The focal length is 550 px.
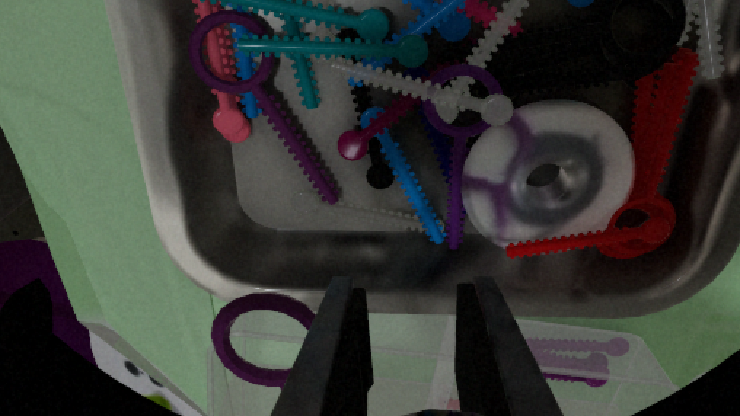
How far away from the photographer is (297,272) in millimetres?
218

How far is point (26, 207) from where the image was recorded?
97.8 centimetres

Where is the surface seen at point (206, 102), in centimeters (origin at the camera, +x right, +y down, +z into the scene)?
(-5.7, -3.8, 19.9)

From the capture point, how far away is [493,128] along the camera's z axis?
186 millimetres

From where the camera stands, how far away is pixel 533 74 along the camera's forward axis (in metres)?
0.19

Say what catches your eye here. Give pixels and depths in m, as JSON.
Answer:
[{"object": "black ligature stick", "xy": [541, 63], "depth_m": 0.180}, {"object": "plum ring ligature stick", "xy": [195, 41], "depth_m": 0.179}, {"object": "elastic chain spool", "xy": [606, 188], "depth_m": 0.194}, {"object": "red ring ligature stick", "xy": [675, 104], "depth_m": 0.177}]

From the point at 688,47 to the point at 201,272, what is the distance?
7.53 inches

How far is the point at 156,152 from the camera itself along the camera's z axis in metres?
0.19

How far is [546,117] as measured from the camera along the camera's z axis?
18.3 centimetres

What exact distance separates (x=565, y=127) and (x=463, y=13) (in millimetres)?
52

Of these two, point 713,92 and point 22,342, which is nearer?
point 22,342

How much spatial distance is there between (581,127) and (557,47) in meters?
0.03

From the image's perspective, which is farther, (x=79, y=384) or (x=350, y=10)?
(x=350, y=10)

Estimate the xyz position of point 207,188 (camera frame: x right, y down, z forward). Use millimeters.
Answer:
(-59, -8, 210)

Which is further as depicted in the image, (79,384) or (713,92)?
(713,92)

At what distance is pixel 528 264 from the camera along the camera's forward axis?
0.22 meters

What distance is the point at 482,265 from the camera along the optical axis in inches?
8.56

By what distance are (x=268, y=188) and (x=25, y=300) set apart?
205 mm
